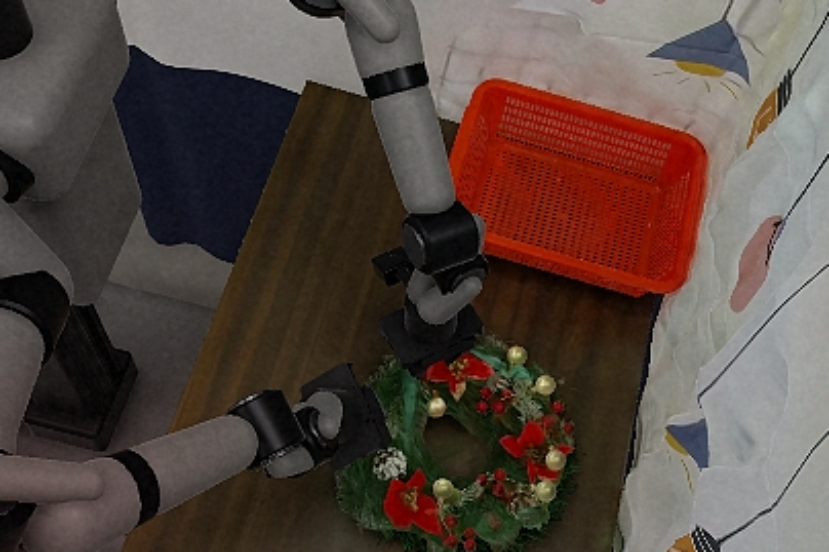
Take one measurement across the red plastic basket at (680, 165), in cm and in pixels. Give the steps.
Actual size ~ 24.0 cm
Opposite edges: (552, 272), (600, 107)
Size in the image = sqrt((600 - 552)**2 + (272 - 107)**2) = 172 px
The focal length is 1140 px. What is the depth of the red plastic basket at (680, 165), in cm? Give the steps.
Distance = focal length * actual size / size in the image = 1140 * 24.0 / 172 = 159.1 cm
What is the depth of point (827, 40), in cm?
110.1
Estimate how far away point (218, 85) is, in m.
1.752
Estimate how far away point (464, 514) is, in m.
1.327
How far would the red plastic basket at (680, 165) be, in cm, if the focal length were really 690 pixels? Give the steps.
Distance = focal length * actual size / size in the image = 690 * 24.0 / 172 = 96.3 cm
